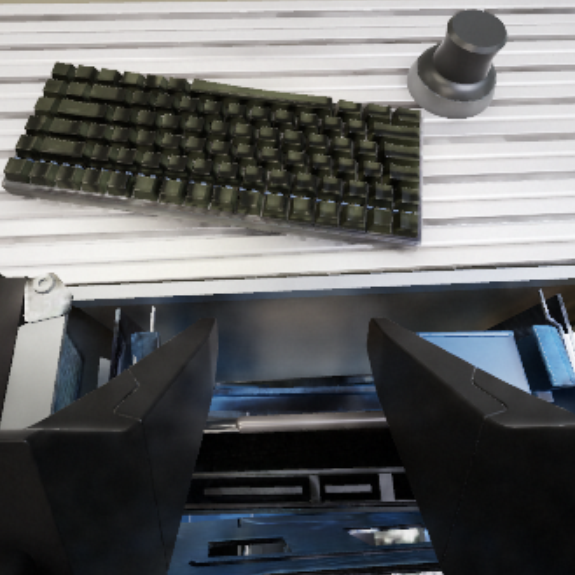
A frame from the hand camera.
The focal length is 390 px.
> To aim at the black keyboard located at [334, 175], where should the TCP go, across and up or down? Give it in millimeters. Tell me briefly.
41 millimetres right and 14 millimetres up, then it's aligned.
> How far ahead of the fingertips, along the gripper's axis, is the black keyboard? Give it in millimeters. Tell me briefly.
Close to 206 millimetres.
